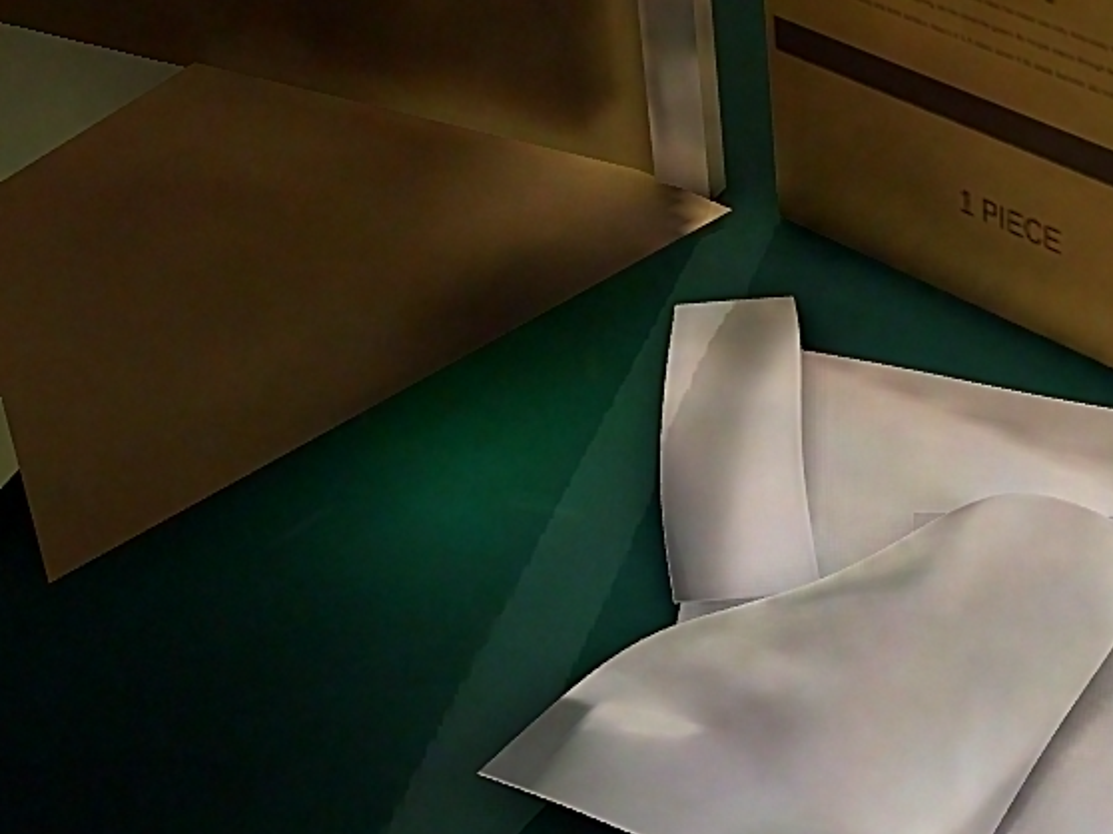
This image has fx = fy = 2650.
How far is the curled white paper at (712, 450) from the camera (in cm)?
71.4
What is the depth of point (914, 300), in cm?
77.8
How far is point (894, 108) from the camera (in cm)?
75.3
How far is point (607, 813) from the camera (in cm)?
59.7
